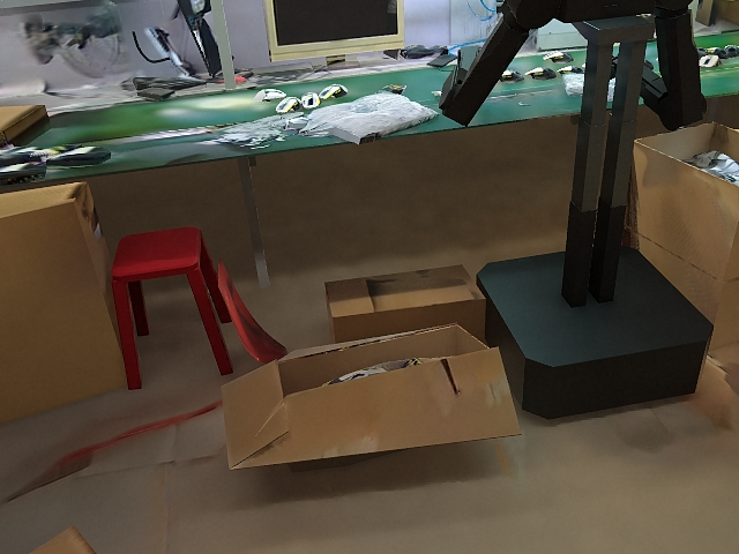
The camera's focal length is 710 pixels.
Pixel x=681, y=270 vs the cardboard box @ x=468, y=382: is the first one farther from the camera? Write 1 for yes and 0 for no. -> 1
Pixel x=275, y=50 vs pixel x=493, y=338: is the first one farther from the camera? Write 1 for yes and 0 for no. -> 1
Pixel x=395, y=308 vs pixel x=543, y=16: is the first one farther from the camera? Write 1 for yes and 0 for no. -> 1
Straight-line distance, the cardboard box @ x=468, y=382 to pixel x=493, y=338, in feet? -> 1.2
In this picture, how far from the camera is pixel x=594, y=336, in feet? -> 7.1
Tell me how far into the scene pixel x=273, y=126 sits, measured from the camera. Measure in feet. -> 8.1
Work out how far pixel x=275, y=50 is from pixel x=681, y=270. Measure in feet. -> 5.9
